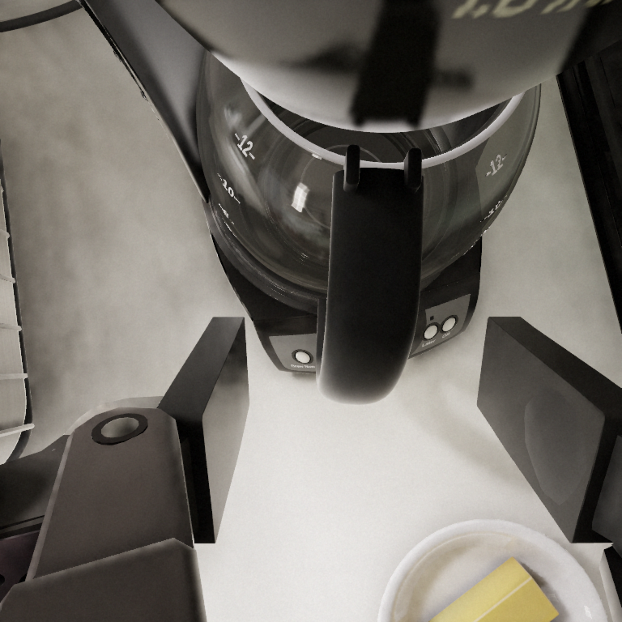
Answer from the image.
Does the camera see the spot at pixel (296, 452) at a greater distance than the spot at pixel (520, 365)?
yes
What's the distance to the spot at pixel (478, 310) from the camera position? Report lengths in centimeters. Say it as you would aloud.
thirty-one centimetres
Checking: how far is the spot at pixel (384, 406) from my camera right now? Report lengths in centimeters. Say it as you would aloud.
thirty centimetres
